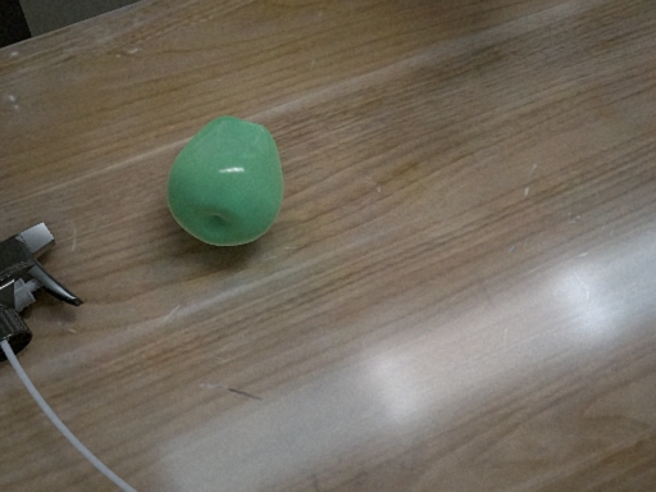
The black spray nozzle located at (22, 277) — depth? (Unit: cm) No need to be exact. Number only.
73
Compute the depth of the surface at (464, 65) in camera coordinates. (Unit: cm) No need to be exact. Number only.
82
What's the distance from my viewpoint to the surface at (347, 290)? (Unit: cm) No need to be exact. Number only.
76
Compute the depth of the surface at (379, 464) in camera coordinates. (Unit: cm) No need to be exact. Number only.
72
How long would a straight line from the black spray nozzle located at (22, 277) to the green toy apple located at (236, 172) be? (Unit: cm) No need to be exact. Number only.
14
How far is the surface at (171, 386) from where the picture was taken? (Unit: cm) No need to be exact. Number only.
73
